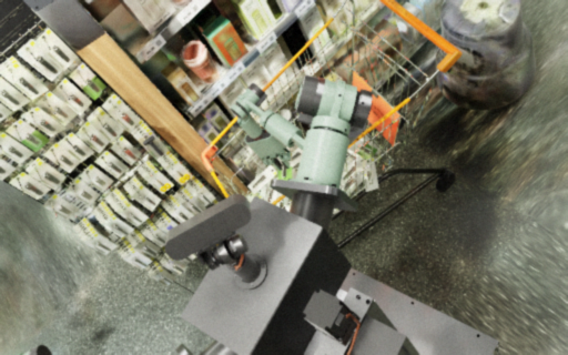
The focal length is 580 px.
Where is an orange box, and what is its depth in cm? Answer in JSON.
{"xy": [222, 41], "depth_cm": 199.1}
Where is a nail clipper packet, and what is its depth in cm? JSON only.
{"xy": [205, 193], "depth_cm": 214.9}
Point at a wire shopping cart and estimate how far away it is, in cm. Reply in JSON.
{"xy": [381, 107], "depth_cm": 201.5}
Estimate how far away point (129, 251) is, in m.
2.09
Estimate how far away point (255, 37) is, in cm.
211.7
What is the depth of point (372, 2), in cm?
238.4
